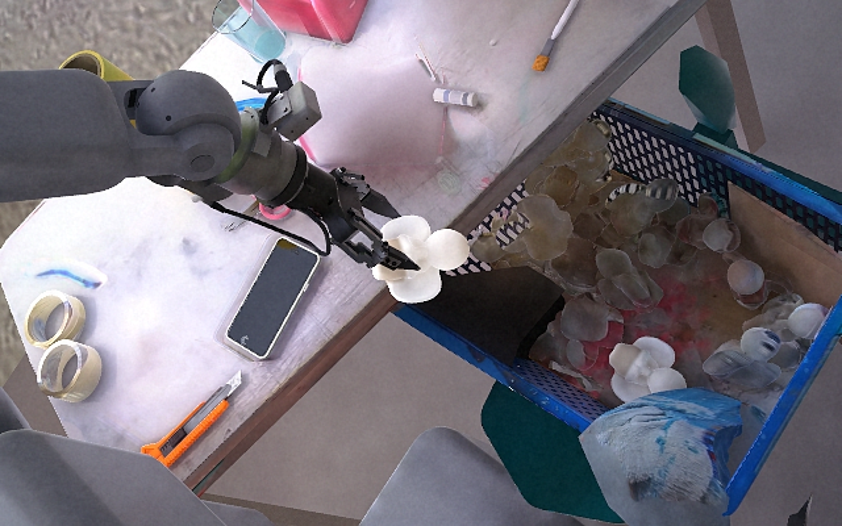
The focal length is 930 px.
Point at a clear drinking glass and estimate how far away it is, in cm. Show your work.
Position in the image: (228, 19)
Opposite edges: (217, 3), (285, 48)
Span in pixels = sqrt((285 - 217)**2 + (48 - 3)**2) = 82 px
Physical span ~ 11.7 cm
Distance = focal length * physical span / span in pixels = 930 * 11.7 / 82 = 132.7 cm
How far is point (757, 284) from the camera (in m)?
1.208
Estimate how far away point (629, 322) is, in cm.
136.2
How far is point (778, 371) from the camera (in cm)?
122.0
